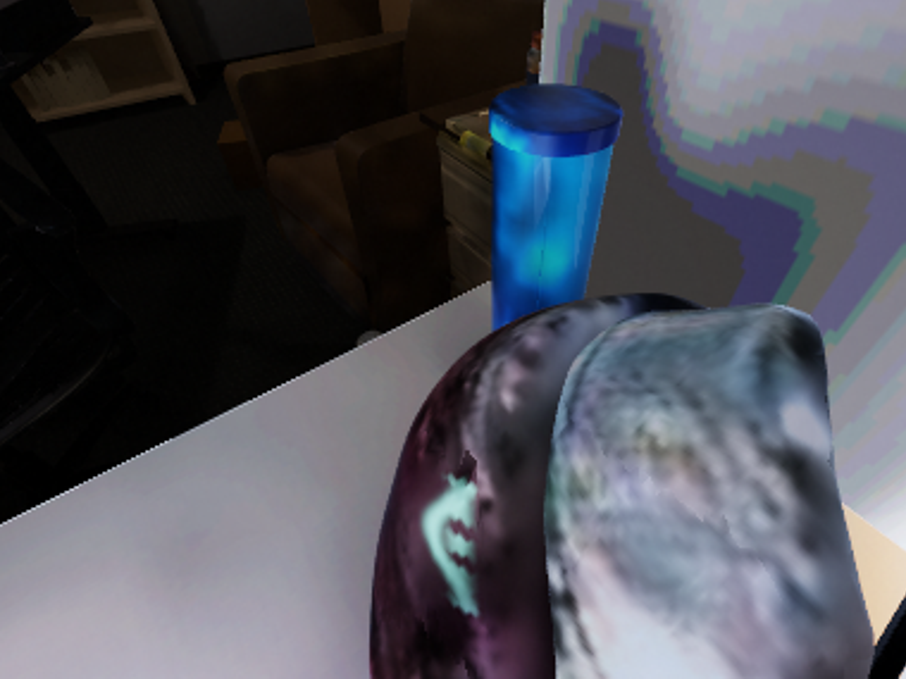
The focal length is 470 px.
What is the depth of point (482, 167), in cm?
83.9
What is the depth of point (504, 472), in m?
0.178
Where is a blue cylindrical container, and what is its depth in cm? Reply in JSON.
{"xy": [563, 158], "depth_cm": 24.8}
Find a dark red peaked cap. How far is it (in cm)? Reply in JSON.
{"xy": [487, 582], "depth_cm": 17.4}
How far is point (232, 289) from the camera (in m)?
1.665
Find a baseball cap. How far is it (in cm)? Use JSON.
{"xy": [661, 463], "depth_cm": 14.8}
